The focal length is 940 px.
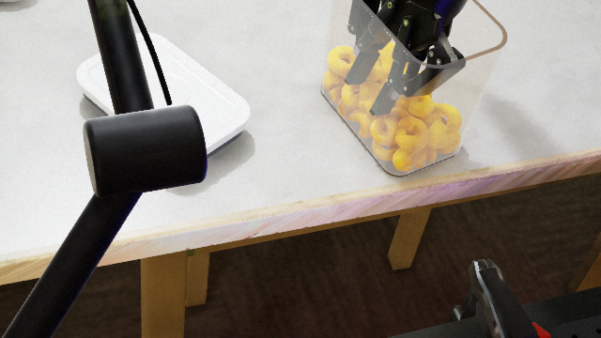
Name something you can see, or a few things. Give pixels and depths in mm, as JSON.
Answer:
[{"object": "clear container", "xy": [418, 121], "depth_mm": 835}]

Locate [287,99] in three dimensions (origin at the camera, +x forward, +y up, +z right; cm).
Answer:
(95.2, 7.0, -1.3)

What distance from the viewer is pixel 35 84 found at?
3.031ft

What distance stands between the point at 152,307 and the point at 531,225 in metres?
1.099

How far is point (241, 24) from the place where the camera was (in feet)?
3.340

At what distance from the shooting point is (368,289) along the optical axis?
1.726 metres

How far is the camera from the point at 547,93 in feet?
3.300

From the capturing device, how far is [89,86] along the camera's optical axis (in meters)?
0.886

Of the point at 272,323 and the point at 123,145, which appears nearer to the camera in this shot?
the point at 123,145

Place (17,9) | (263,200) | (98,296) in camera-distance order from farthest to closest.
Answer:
1. (98,296)
2. (17,9)
3. (263,200)

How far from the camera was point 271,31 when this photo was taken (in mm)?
1017

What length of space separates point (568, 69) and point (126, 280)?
93.5 centimetres

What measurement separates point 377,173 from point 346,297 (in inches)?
33.08

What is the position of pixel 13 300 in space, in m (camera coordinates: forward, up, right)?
(1.622, -0.228, -0.496)

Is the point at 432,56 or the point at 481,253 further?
the point at 481,253

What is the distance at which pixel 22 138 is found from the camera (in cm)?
87.6

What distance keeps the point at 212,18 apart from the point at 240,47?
0.176 feet

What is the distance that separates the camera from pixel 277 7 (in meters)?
1.044
